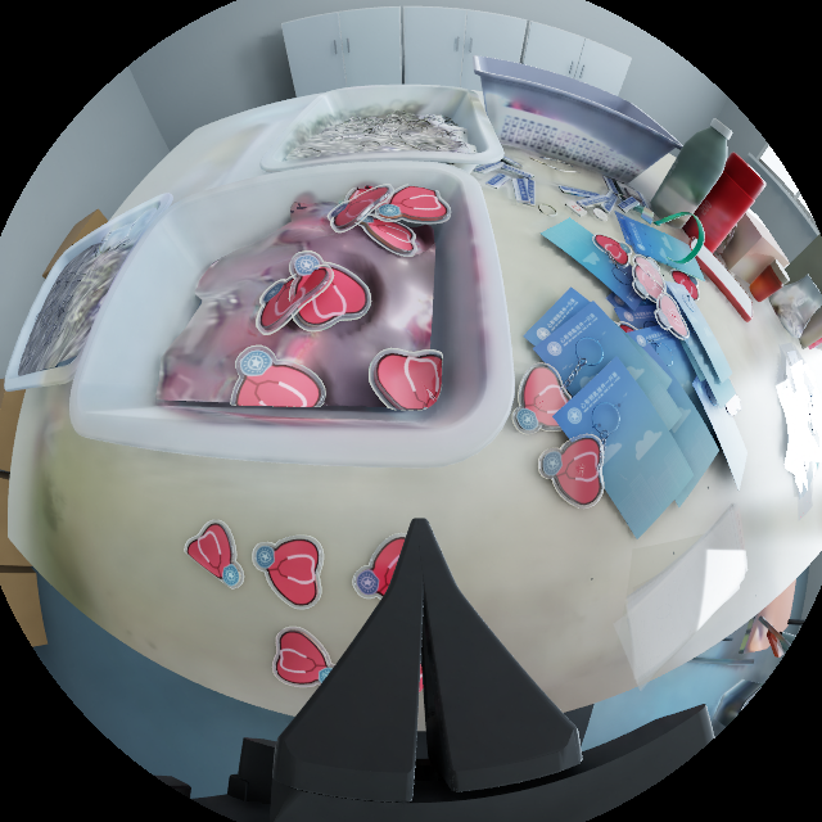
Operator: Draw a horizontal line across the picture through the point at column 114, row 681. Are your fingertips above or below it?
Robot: Above.
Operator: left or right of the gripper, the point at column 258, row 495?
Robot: Left.
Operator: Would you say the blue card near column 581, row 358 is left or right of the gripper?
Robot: Right.
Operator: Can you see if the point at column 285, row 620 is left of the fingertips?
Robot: Yes.
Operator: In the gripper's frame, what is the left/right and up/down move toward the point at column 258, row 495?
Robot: 11.7 cm left, 7.8 cm down.
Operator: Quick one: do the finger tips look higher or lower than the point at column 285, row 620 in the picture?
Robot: Higher.
